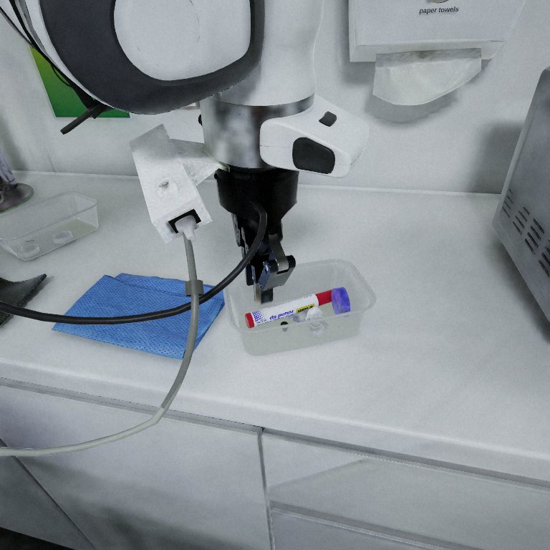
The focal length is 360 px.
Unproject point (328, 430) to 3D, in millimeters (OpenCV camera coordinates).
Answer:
(54, 158, 370)

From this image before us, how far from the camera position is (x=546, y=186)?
1.454 feet

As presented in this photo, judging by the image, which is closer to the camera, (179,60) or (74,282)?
(179,60)

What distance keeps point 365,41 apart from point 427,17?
0.289 feet

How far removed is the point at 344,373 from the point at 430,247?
313mm

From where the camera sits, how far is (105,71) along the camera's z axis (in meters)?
0.172

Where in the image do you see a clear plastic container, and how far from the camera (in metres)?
(49, 216), 0.707 metres

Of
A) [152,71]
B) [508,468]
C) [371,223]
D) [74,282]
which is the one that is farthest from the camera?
[371,223]

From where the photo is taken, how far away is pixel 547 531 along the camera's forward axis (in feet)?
1.290

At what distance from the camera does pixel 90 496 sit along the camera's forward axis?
2.177 feet

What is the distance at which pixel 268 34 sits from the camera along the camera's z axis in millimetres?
215

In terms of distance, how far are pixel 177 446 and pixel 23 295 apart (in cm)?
30.4

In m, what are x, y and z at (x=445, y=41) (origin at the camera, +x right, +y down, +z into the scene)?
(0.247, -0.338, 0.527)

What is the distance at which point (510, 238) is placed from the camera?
53.1 cm

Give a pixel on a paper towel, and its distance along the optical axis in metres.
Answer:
(426, 69), 0.592 metres

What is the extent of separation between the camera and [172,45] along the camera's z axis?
175 millimetres

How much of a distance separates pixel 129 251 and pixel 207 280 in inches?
6.99

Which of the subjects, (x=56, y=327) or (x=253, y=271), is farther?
(x=56, y=327)

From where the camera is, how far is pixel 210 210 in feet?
2.464
